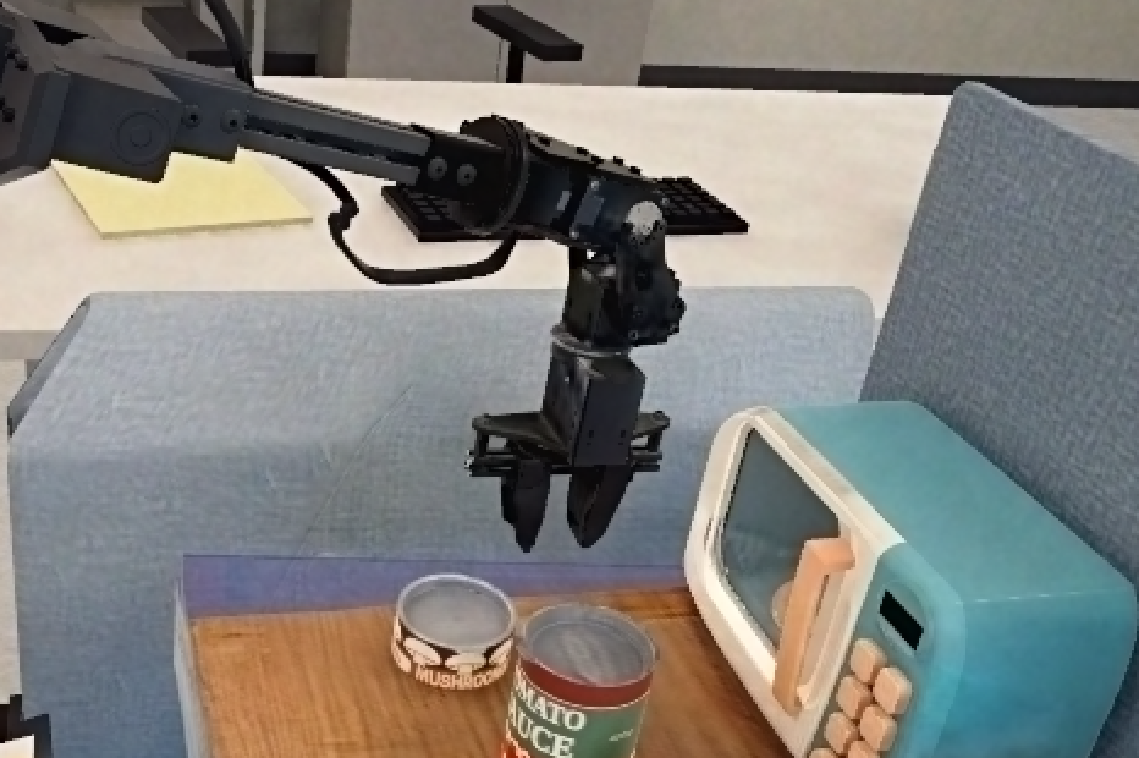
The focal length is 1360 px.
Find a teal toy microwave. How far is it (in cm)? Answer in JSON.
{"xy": [978, 612], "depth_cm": 59.0}
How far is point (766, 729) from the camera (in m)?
0.734
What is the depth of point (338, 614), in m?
0.788
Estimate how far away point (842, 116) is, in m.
1.846
